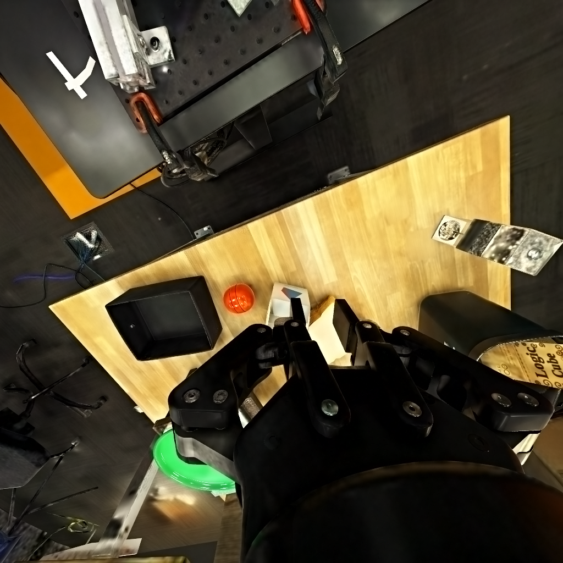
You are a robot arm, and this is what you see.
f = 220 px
Comparing the spot at pixel [39, 290] with the black open box seen at [153, 324], the object at greater depth is the spot at pixel [39, 290].
Looking through the camera, the spot at pixel [431, 7] is about 31.4 in away.
Behind the spot at pixel [295, 230], at a greater camera distance, sits the spot at pixel [55, 225], by 28.8 in.
The real-world distance between the spot at pixel [431, 7] and the spot at pixel [295, 230] is approximately 43.3 in.
